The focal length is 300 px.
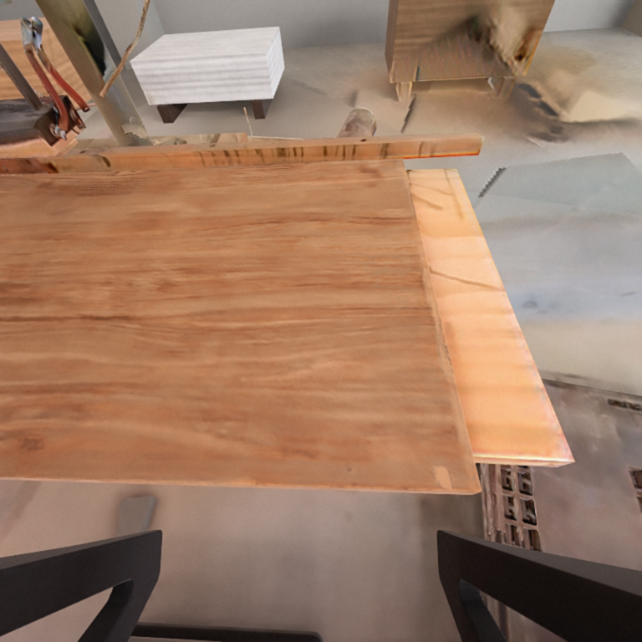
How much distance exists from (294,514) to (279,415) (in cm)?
82.6

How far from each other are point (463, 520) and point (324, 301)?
0.89 meters

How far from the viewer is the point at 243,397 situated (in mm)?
189

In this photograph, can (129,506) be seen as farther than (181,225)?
Yes

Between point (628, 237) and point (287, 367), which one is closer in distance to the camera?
point (287, 367)

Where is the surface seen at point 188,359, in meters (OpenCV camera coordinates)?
(-0.091, 0.027, 0.208)

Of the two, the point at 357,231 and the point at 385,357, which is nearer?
the point at 385,357

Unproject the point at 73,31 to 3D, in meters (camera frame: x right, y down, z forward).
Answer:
(-0.282, -0.330, 0.342)

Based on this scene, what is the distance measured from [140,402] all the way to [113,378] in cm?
3.0

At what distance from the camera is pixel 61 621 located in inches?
29.44

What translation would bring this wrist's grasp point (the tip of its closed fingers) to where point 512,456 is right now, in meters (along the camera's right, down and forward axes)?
(0.117, 0.003, 0.076)

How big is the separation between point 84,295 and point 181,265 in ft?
0.26

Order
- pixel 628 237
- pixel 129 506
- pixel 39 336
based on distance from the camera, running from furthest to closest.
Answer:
pixel 628 237
pixel 129 506
pixel 39 336

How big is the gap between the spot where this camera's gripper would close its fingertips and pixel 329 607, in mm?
889

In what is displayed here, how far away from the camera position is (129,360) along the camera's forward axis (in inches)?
8.28

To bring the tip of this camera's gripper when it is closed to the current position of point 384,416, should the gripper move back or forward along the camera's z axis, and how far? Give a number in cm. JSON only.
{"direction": "forward", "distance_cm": 7.9}

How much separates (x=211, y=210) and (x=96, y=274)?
120mm

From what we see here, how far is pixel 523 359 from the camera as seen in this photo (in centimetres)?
20.8

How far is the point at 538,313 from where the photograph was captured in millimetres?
1180

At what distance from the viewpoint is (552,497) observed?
718mm

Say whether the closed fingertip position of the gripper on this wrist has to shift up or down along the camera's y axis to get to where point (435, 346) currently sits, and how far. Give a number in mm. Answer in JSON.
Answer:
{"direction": "up", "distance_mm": 58}

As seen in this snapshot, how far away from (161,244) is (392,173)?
24.7 centimetres

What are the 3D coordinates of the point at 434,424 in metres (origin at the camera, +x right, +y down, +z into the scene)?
(0.065, 0.059, 0.173)

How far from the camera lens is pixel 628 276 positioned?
125.7 centimetres

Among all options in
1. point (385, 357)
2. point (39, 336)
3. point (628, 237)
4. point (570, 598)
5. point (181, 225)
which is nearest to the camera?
point (570, 598)

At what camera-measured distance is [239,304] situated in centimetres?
23.3

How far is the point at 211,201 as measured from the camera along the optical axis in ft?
1.04
